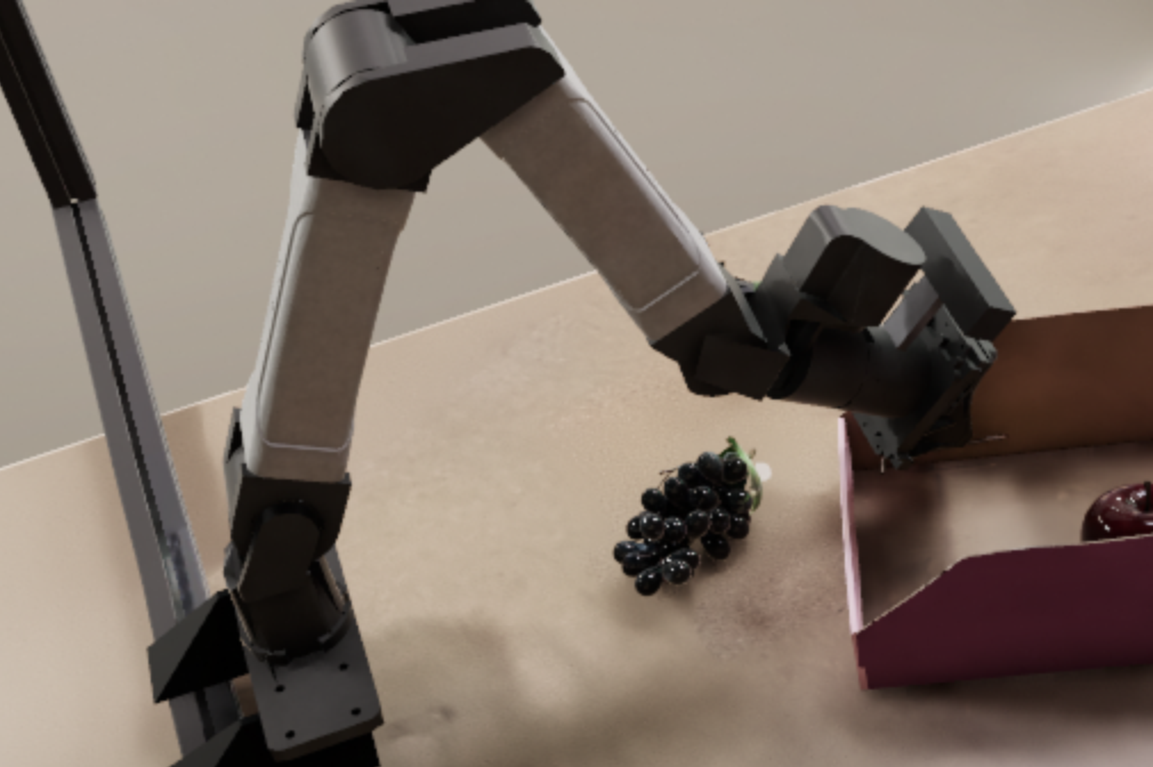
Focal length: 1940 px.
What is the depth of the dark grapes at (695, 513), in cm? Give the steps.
Real span ≈ 11.5 cm
Edge pixels: (616, 560), (760, 475)
Apparent span = √((760 − 616)² + (560 − 475)²) = 167 px
Depth = focal length × real span / apparent span = 1940 × 11.5 / 167 = 133.6 cm
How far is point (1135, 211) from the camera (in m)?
1.55
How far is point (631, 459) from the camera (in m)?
1.42
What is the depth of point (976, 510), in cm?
131.9
